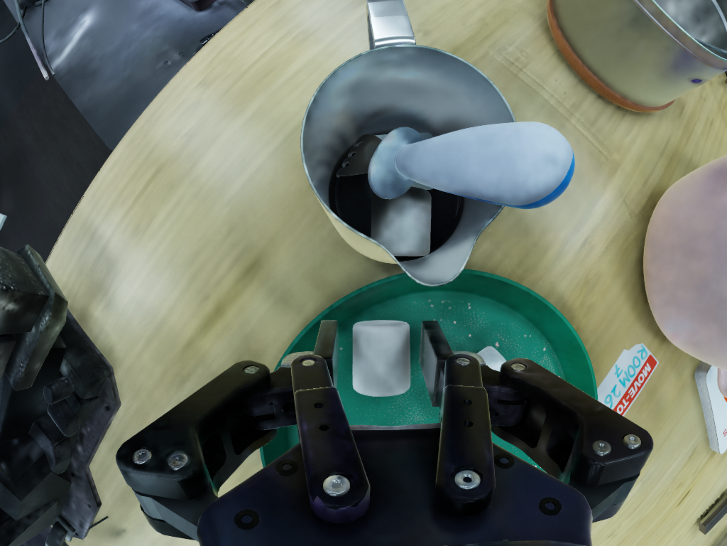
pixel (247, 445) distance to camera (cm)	10.3
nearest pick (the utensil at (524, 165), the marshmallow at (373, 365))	utensil
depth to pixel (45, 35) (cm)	23.6
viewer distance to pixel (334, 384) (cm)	12.8
